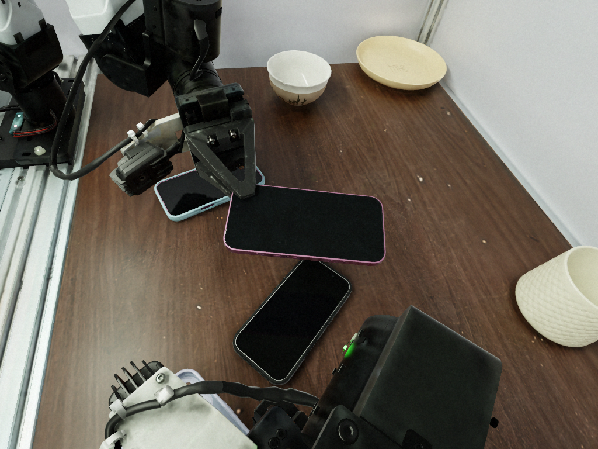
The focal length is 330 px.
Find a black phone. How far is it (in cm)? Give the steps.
Location: (300, 292)
Edges: (255, 363), (334, 271)
Apparent size = √((334 − 255)² + (363 − 271)²) = 121 px
Actual size ≈ 14.5 cm
Distance from the camera = focal length × actual size / apparent size = 330 × 14.5 / 121 = 39.5 cm
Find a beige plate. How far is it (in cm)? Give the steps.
Location: (392, 57)
Edges: (356, 52), (444, 74)
Apparent size = √((444 − 356)² + (74 − 52)²) = 91 px
Actual size ≈ 19.8 cm
Distance from the camera = focal length × actual size / apparent size = 330 × 19.8 / 91 = 71.8 cm
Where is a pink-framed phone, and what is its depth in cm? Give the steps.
Location: (351, 235)
Edges: (227, 217), (384, 232)
Apparent size = √((384 − 227)² + (232 − 217)²) = 158 px
Actual size ≈ 14.7 cm
Distance from the camera = focal length × actual size / apparent size = 330 × 14.7 / 158 = 30.7 cm
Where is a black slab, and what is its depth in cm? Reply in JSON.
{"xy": [267, 377], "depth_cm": 34.3}
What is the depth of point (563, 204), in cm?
54.4
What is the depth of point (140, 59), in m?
0.361
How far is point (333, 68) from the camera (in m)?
0.726
